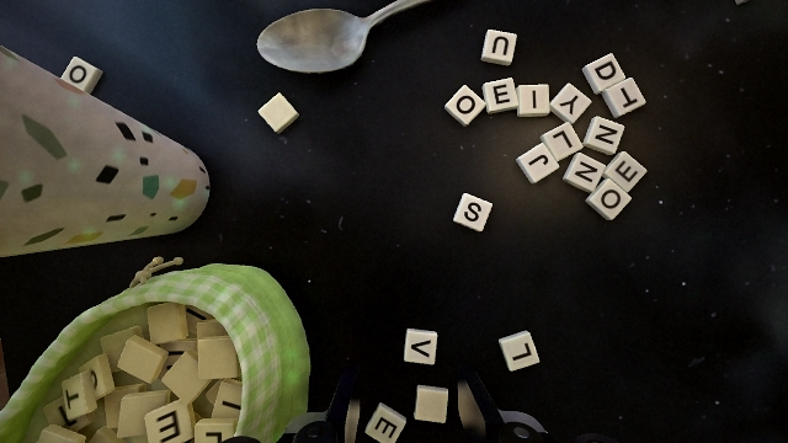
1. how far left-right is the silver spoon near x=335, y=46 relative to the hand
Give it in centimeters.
Left by 4.4 centimeters
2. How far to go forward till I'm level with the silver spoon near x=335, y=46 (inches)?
Roughly 1.6 inches
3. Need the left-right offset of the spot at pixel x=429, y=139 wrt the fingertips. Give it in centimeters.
Right by 1.5 centimeters
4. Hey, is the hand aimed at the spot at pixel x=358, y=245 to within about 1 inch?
No
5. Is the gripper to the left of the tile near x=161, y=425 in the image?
No
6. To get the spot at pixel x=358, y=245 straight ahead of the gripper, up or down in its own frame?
Up
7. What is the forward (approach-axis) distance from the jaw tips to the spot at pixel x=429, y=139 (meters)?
Roughly 0.040 meters
